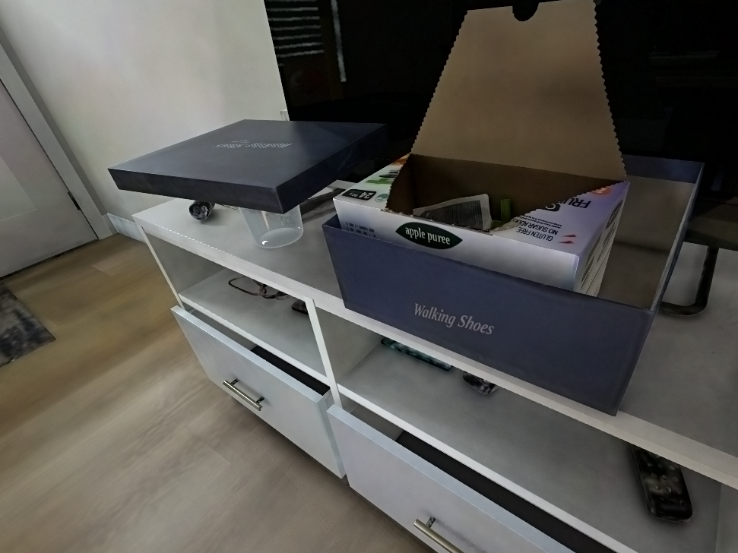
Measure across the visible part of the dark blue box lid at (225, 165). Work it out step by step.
Physical size ≈ 33.6 cm
Edge pixels: (124, 162), (353, 169)
Size in pixels = √((353 − 124)² + (169 − 162)²) = 229 px
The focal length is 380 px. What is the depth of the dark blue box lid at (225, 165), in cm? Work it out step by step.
Distance = focal length × physical size ÷ size in pixels = 380 × 33.6 ÷ 229 = 55.8 cm
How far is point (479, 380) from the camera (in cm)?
59.6
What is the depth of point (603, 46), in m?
0.409
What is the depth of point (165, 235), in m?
0.757
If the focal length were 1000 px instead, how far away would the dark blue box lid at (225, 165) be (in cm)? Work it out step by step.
Distance = focal length × physical size ÷ size in pixels = 1000 × 33.6 ÷ 229 = 146.7 cm
